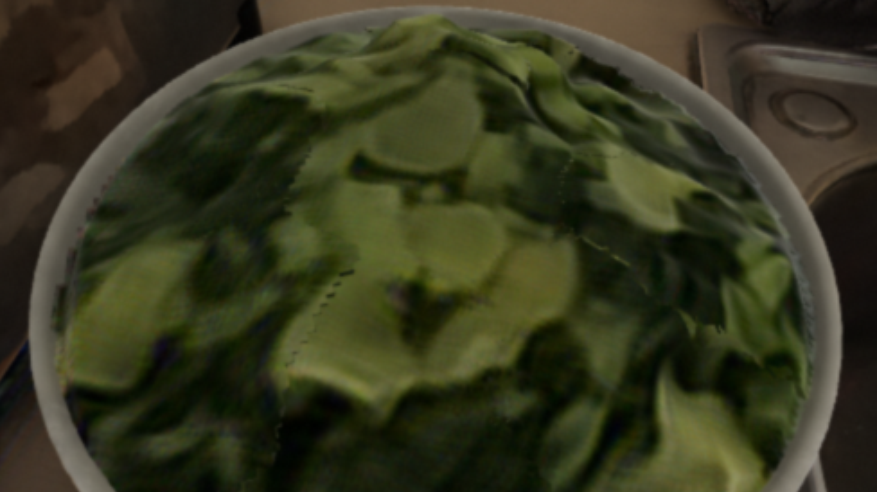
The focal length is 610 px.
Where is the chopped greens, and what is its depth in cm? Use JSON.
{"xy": [374, 166], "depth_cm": 10.6}
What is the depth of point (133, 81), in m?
0.19
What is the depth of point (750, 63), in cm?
29.2
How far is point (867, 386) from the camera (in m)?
0.36
